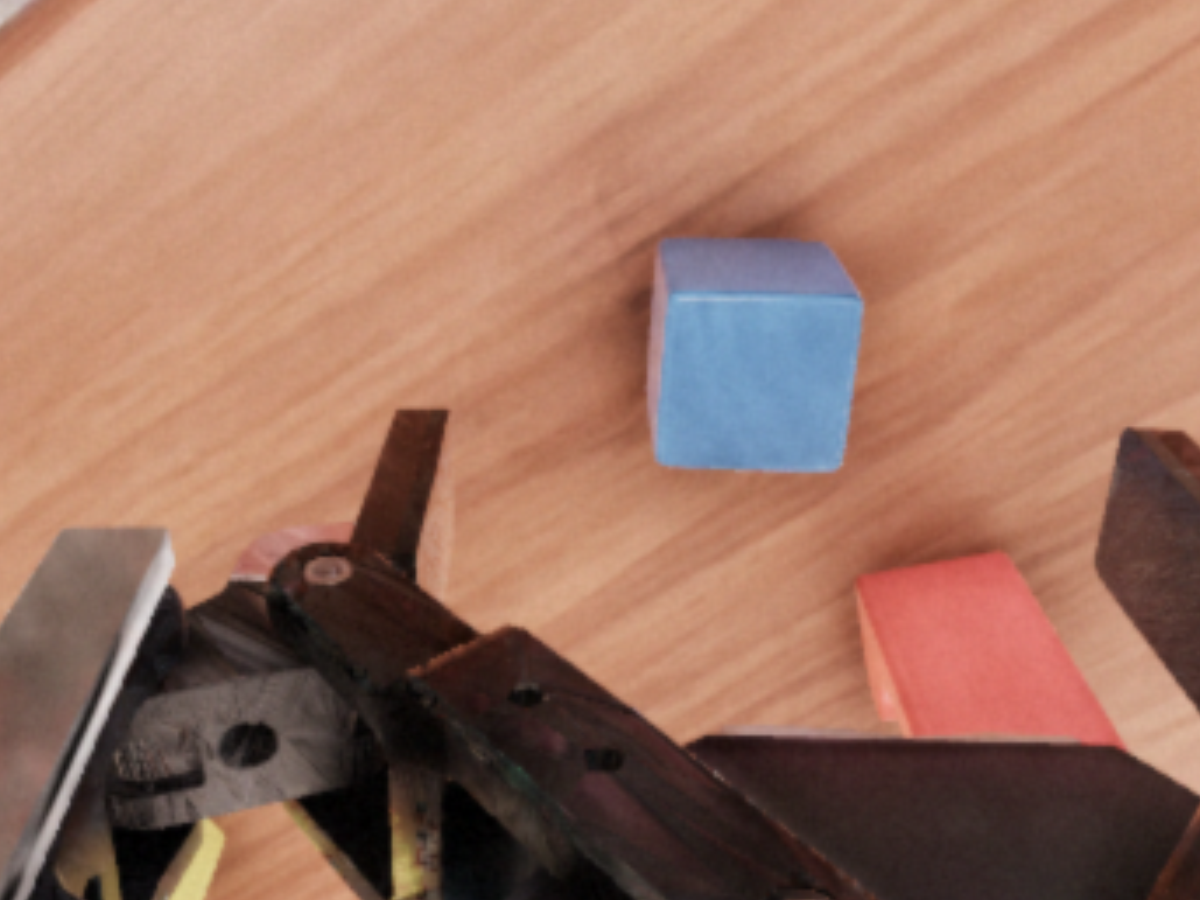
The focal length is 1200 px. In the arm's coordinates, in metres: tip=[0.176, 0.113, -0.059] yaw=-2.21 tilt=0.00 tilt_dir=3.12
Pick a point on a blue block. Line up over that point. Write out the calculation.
Blue block: at (771, 306)
Going straight down, the gripper lands at: (746, 388)
Error right in the picture ~ 0.002 m
Error up in the picture ~ 0.014 m
Picture right, in the arm's axes = (cos(yaw), sin(yaw)) = (cos(-2.21), sin(-2.21)) = (-0.597, -0.803)
Picture up, in the arm's axes = (-sin(yaw), cos(yaw)) = (0.803, -0.597)
Move = error right * picture right + error up * picture up = 0.002 * (-0.597, -0.803) + 0.014 * (0.803, -0.597) = (0.010, -0.010) m
Goal = tip + move = (0.176, 0.113) + (0.010, -0.010) = (0.186, 0.103) m
Length of the move = sqrt(0.010**2 + (-0.010)**2) = 0.014 m
Lined up to begin with (within 0.02 m)? 0.014 < 0.02, so yes
